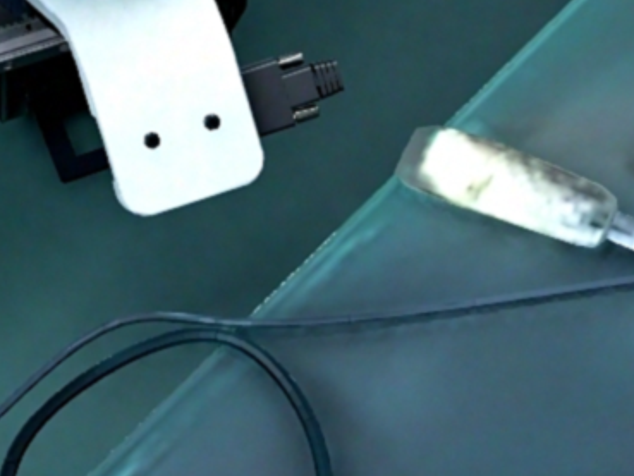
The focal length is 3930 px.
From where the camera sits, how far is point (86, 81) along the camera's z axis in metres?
1.231

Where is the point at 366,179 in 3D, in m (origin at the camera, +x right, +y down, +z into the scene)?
(0.017, -0.020, 1.362)

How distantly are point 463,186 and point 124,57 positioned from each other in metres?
0.167

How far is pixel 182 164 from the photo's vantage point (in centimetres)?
123.8

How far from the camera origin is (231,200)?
4.452 ft

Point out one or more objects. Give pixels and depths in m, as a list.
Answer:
- white rounded block [469, 170]: 1.108 m

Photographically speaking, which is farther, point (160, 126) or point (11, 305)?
point (11, 305)

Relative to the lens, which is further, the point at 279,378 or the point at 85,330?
the point at 85,330

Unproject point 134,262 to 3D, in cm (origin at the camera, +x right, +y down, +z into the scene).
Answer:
(-6.2, 0.8, 134.6)

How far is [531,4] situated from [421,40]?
0.042 m

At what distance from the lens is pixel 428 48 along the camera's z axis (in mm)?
1384

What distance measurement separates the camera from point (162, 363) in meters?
1.330

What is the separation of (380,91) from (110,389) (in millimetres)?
146

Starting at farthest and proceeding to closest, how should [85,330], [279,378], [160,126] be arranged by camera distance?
[85,330]
[160,126]
[279,378]

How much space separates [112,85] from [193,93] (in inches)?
1.02

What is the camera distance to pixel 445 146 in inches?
43.89

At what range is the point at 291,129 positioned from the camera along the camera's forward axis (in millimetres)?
1369

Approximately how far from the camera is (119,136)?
1.232 metres
